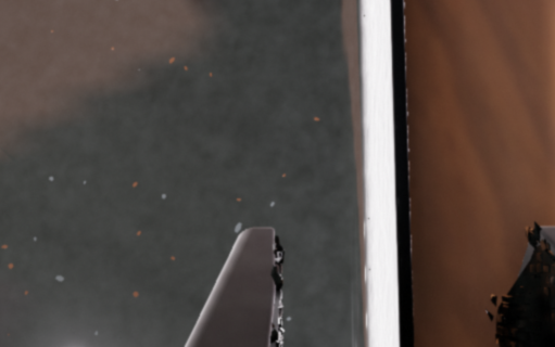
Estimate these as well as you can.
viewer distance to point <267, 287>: 0.077 meters
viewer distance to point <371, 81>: 0.127 meters
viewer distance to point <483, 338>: 0.136 meters
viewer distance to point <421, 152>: 0.145 meters
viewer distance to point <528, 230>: 0.093 meters
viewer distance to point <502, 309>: 0.098 meters
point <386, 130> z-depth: 0.107 meters
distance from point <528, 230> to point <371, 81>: 0.044 meters
